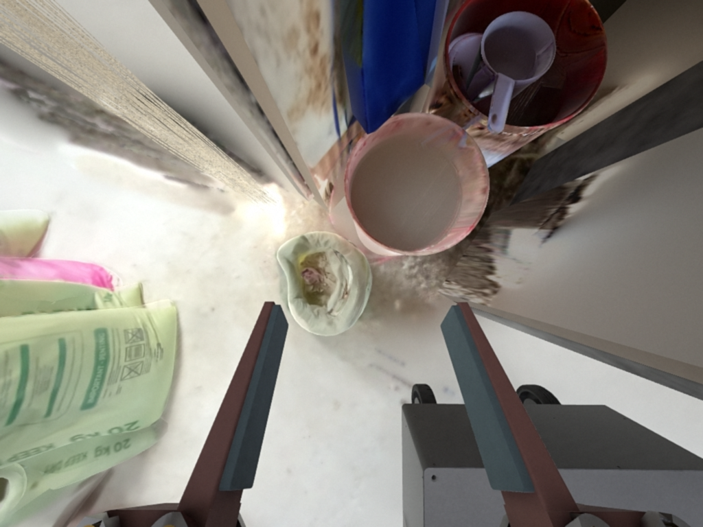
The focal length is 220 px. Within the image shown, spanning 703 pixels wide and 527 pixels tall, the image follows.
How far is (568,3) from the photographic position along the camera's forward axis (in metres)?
0.43

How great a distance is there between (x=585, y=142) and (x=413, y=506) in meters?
1.01

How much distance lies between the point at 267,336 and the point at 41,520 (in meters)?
1.19

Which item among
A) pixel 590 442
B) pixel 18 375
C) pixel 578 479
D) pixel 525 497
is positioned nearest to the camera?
pixel 525 497

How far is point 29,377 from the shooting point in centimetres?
51.2

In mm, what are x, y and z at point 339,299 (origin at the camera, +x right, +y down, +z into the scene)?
(-32, 97, 587)

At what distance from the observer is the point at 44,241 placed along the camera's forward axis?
82.9 centimetres

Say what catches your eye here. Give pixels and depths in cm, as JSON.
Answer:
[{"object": "pinkish-white bucket", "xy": [439, 184], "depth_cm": 52.6}, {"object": "lilac plastic scoop", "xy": [499, 61], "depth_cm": 43.1}]

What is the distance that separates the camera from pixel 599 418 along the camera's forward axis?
1.752 feet

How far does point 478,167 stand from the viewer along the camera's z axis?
461 mm

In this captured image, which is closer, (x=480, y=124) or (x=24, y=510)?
(x=480, y=124)

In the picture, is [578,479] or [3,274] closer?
[578,479]

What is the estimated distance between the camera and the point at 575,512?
53 mm

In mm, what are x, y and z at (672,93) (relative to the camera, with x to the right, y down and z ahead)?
(641, -340, 434)

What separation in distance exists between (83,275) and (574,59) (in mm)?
1526

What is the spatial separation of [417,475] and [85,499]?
48.44 inches

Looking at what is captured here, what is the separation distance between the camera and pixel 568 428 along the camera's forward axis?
1.650 feet

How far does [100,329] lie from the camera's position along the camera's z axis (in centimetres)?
62.8
